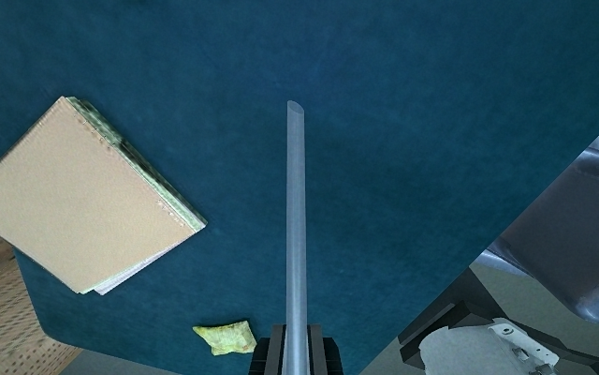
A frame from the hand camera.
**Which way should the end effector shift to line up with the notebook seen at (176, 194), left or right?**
Left.

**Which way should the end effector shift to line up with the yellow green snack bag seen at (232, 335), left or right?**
Left.

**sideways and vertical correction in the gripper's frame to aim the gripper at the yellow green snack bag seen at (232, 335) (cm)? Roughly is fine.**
Left by 13 cm / down by 28 cm.

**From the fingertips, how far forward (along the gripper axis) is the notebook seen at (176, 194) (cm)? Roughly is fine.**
21 cm.

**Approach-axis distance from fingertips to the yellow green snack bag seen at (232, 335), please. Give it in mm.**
251 mm.

